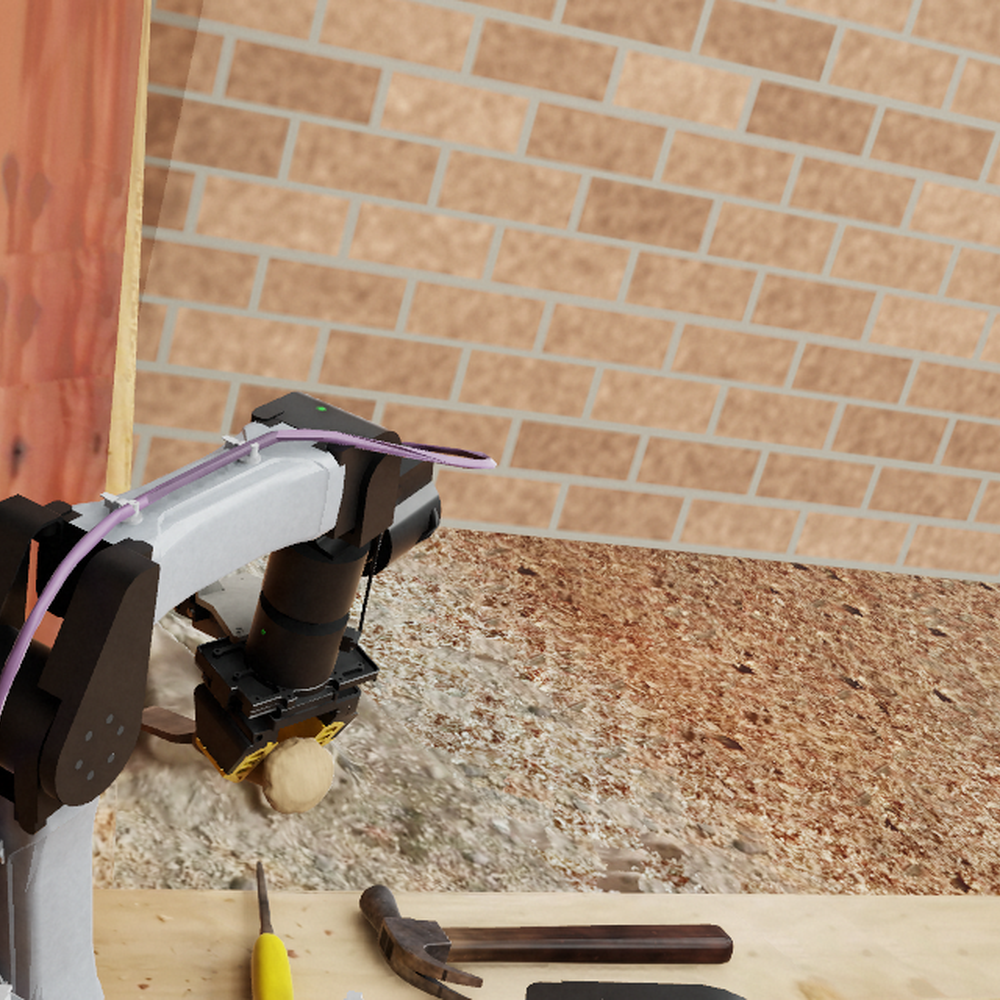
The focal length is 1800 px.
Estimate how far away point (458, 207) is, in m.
2.721
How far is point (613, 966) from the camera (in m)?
1.413
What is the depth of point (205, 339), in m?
2.677
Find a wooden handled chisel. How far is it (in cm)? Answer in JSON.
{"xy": [305, 766], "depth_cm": 114.0}
